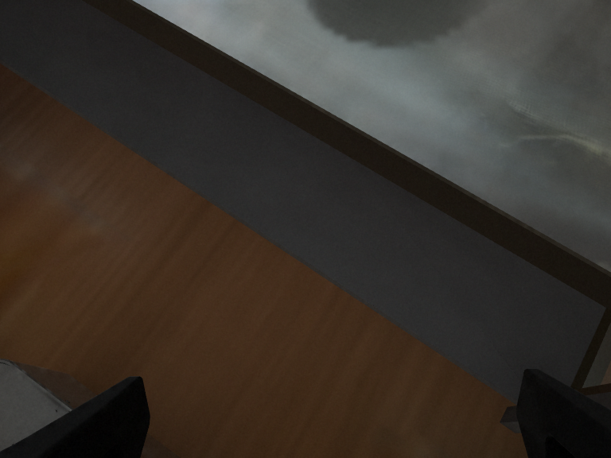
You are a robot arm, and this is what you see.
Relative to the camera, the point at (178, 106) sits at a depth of 108 cm.
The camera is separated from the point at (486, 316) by 86 cm.
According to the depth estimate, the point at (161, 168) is 104 cm from the camera.
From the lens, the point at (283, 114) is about 41 cm away.
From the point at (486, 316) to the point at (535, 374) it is 82 cm.
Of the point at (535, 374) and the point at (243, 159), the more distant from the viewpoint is the point at (243, 159).
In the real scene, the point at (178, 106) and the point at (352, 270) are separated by 55 cm, point to point.
